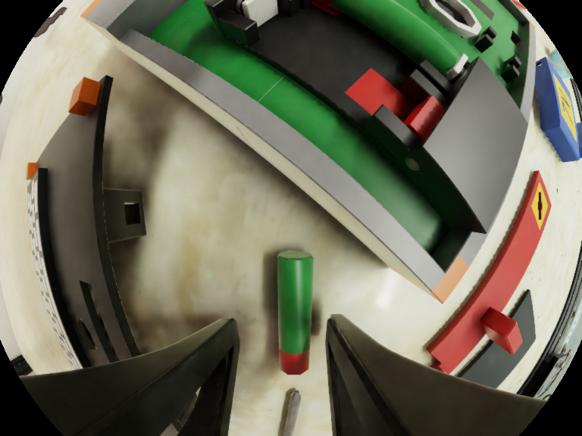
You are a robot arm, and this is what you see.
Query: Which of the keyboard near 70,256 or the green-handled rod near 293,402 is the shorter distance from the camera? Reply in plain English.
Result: In the comparison between the keyboard near 70,256 and the green-handled rod near 293,402, the closer to the camera is the keyboard.
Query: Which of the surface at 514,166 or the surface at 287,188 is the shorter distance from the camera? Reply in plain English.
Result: In the comparison between the surface at 514,166 and the surface at 287,188, the closer to the camera is the surface at 514,166.
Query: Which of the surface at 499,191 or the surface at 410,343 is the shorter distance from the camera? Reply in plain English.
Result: In the comparison between the surface at 499,191 and the surface at 410,343, the closer to the camera is the surface at 499,191.
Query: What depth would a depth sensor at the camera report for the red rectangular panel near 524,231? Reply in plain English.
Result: Along the camera's viewing axis, the red rectangular panel near 524,231 is 72 millimetres out.
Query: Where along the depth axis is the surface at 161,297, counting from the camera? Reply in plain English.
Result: From the lens, the surface at 161,297 is about 83 millimetres away.
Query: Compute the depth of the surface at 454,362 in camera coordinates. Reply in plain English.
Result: The surface at 454,362 appears at a camera distance of 77 millimetres.
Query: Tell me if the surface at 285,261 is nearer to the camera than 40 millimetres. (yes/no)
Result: No
